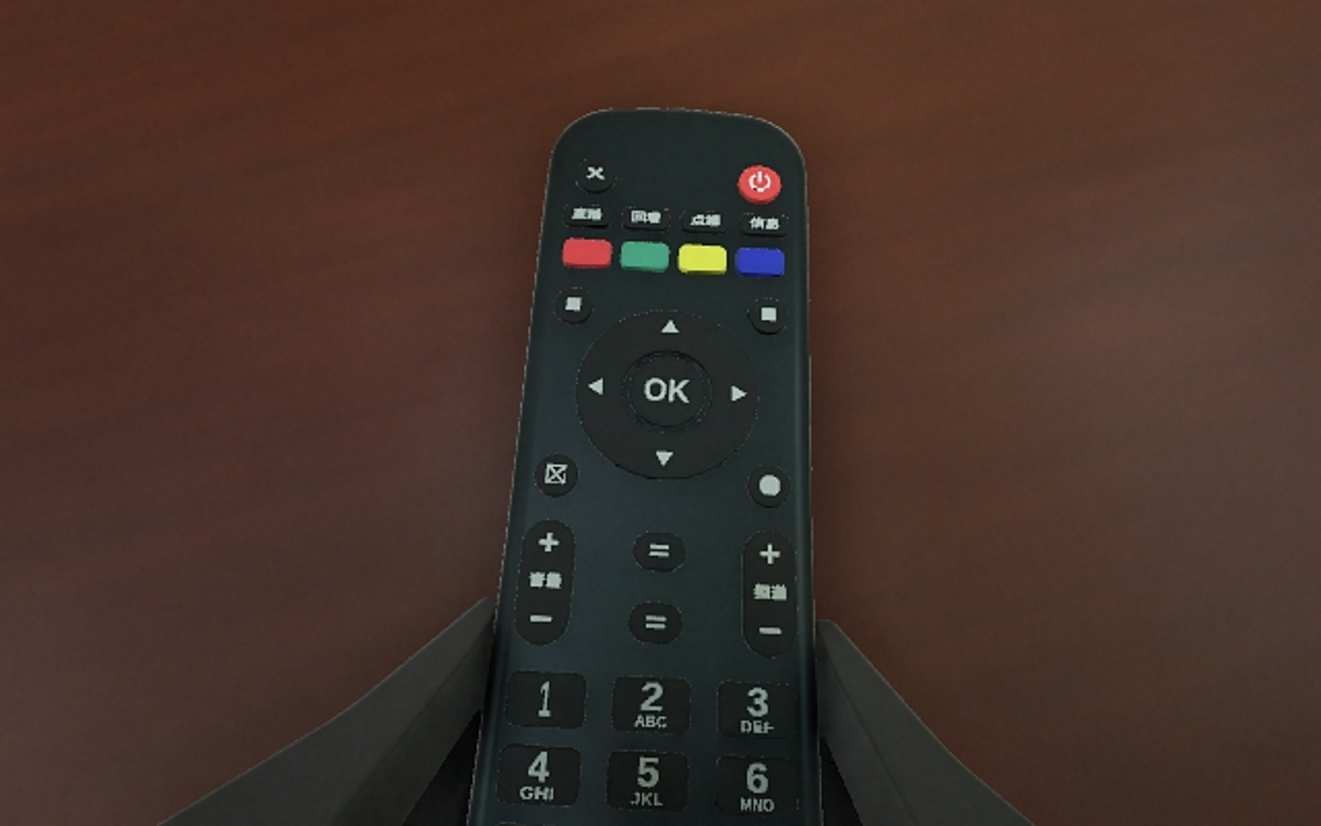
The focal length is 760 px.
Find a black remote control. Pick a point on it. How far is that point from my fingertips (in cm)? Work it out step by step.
Where the fingertips would meet: at (656, 641), depth: about 10.9 cm
Black remote control: at (704, 564), depth: about 10.0 cm
Forward = object depth - fingertip depth = 10.0 - 10.9 = -0.9 cm
Right of the fingertips: about 0.6 cm
Down from the fingertips: about -1.3 cm
Straight-line distance = sqrt(forward^2 + right^2 + down^2) = sqrt((-0.9)^2 + 0.6^2 + (-1.3)^2) = 1.7 cm
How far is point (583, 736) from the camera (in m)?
0.09
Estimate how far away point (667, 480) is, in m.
0.10
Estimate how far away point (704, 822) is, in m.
0.09
